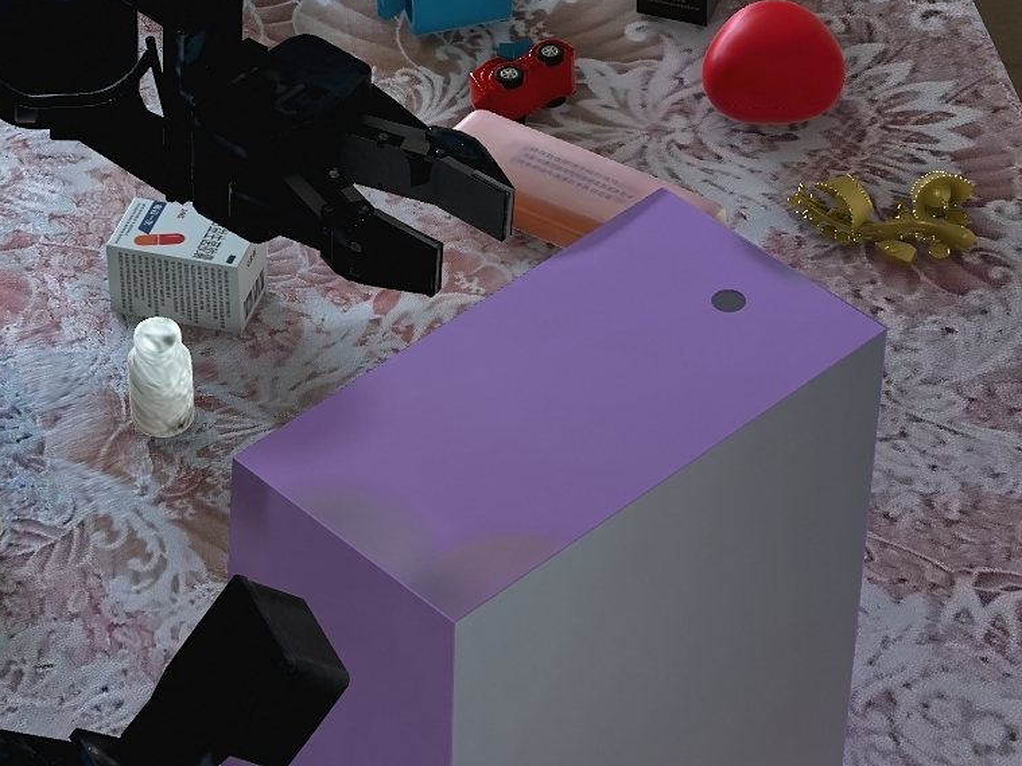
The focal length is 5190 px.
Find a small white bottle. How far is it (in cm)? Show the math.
Pixel: (162, 397)
Opposite edges: (155, 317), (164, 437)
Apparent span = sqrt((164 - 155)^2 + (437 - 317)^2) = 120 px
True span ≈ 5.9 cm
Distance from the camera = focal length * true span / apparent span = 5190 * 5.9 / 120 = 255.2 cm
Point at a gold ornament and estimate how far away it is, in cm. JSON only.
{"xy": [914, 225], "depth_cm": 252.5}
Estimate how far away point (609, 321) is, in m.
2.043
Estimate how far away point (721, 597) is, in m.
2.057
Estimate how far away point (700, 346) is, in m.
2.032
